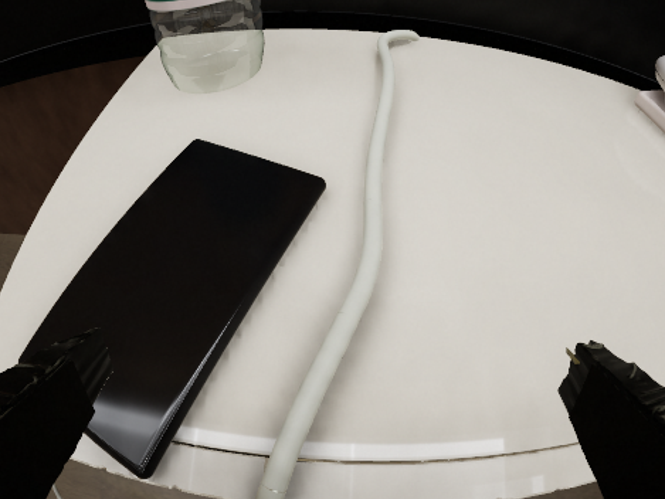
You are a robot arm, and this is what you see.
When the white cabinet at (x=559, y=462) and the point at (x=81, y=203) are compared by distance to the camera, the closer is the white cabinet at (x=559, y=462).
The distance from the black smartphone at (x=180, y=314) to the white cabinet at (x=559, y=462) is 5.7 inches.
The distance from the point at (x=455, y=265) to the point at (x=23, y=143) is 25.9 inches.
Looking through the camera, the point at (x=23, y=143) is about 17.6 inches away.
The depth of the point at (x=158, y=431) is 3.9 inches.
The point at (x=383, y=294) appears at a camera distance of 5.4 inches.
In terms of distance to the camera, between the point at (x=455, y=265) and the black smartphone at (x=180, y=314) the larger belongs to the point at (x=455, y=265).
